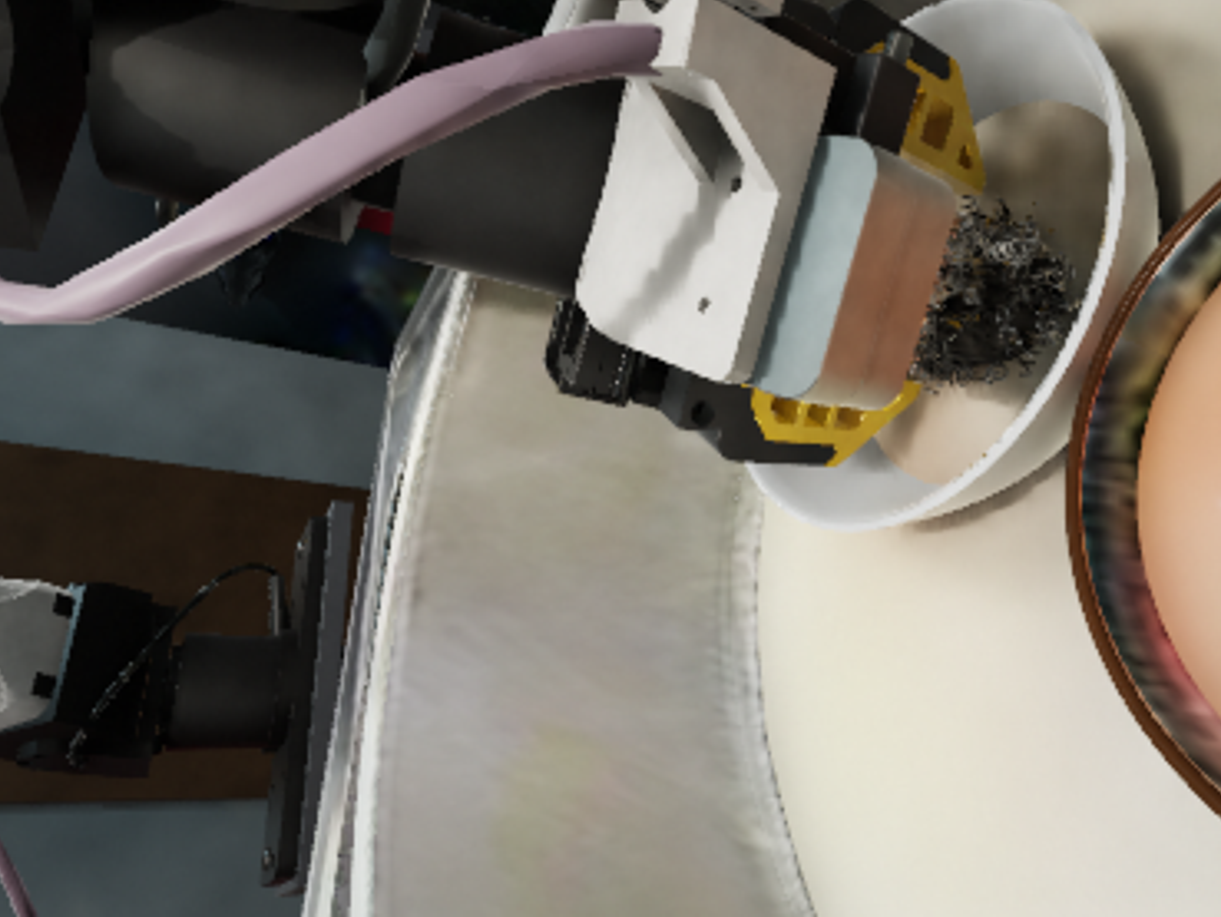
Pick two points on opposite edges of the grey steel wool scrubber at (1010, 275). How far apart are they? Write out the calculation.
Actual size ≈ 4.4 cm
Opposite edges: (978, 384), (1029, 215)
Size in pixels = √((1029 - 978)² + (384 - 215)²) = 177 px
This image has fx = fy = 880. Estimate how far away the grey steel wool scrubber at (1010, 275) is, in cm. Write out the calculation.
Depth = focal length · actual size / size in pixels = 880 · 4.4 / 177 = 21.9 cm
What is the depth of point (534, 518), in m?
0.30
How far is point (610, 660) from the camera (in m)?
0.29
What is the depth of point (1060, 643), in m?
0.19
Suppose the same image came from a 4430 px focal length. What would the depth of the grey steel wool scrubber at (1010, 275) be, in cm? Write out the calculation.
Depth = focal length · actual size / size in pixels = 4430 · 4.4 / 177 = 110.1 cm
